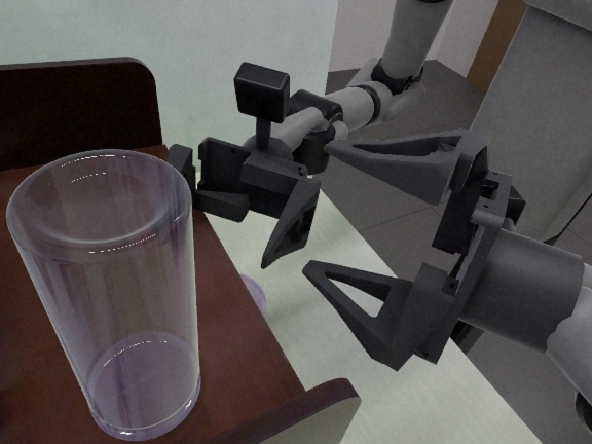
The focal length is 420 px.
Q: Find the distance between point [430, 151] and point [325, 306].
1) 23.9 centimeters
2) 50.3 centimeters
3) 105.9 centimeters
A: 2
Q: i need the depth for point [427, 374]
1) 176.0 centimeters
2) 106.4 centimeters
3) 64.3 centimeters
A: 3
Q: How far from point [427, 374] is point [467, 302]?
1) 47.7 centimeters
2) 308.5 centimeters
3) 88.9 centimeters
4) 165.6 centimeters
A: 1
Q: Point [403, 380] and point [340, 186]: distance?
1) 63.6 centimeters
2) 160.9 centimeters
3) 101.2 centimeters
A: 2
